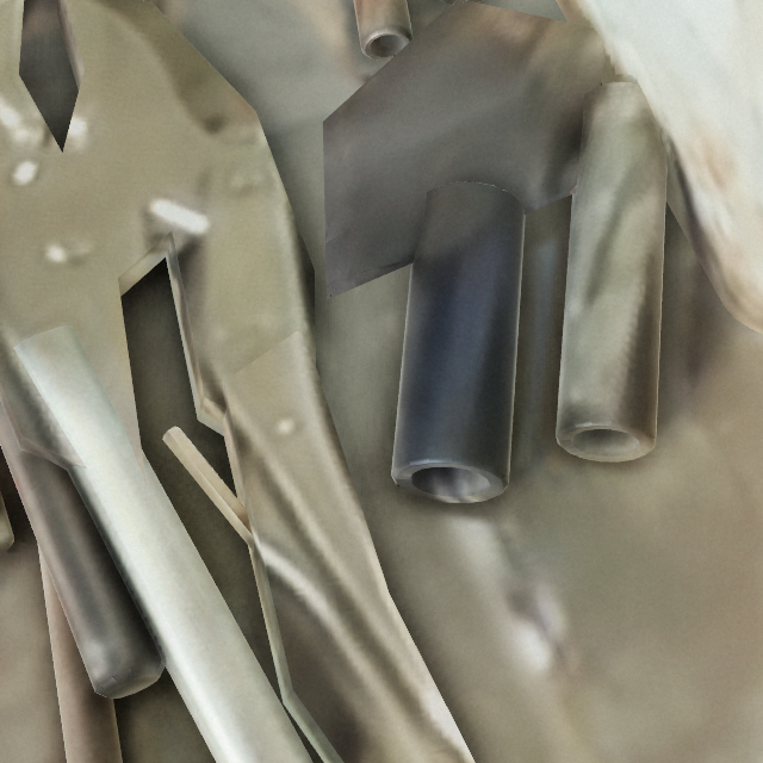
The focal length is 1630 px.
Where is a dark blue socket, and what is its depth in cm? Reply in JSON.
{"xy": [466, 444], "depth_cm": 30.8}
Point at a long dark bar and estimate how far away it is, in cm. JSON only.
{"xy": [84, 576], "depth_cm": 30.1}
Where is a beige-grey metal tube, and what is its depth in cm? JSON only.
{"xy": [619, 197], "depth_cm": 33.4}
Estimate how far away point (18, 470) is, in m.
0.311
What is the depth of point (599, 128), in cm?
34.4
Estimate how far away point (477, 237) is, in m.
0.327
